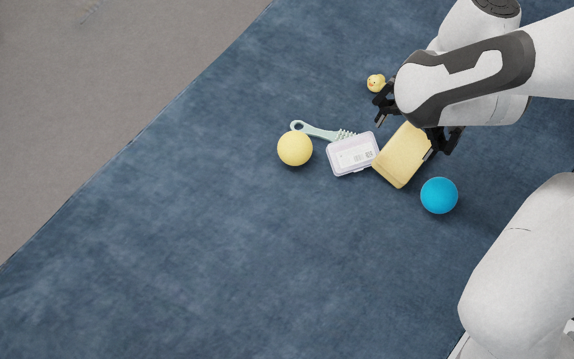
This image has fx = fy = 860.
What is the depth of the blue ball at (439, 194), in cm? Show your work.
Actual size: about 6.3 cm
Edges: (439, 176), (439, 213)
Apparent size = 213 - 176 = 37 px
Depth = focal length * actual size / apparent size = 860 * 6.3 / 37 = 146.4 cm
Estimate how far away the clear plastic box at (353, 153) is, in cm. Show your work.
Actual size: about 9.1 cm
Edges: (329, 162), (377, 146)
Apparent size = sqrt((377 - 329)^2 + (162 - 146)^2) = 51 px
Depth = focal length * actual size / apparent size = 860 * 9.1 / 51 = 153.5 cm
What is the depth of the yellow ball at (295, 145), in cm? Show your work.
Actual size: about 6.3 cm
Edges: (295, 130), (295, 165)
Apparent size = 165 - 130 = 35 px
Depth = focal length * actual size / apparent size = 860 * 6.3 / 35 = 154.8 cm
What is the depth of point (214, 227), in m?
1.517
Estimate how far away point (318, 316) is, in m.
1.399
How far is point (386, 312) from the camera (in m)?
1.392
